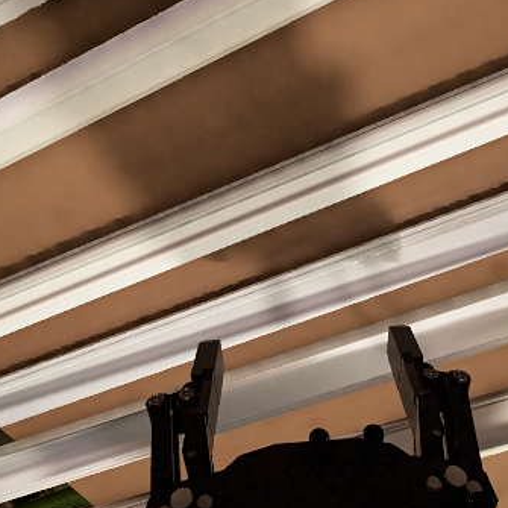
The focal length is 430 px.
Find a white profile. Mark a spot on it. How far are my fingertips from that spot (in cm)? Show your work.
Where the fingertips would meet: at (305, 345), depth ≈ 17.9 cm
White profile: at (454, 234), depth ≈ 22.6 cm
Ahead = object depth - fingertip depth = 22.6 - 17.9 = 4.7 cm
Right of the fingertips ≈ 7.8 cm
Down from the fingertips ≈ -4.5 cm
Total distance = √(ahead² + right² + down²) = √(4.7² + 7.8² + (-4.5)²) = 10.2 cm
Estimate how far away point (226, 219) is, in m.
0.210
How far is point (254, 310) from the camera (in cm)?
23.9
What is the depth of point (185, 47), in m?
0.169
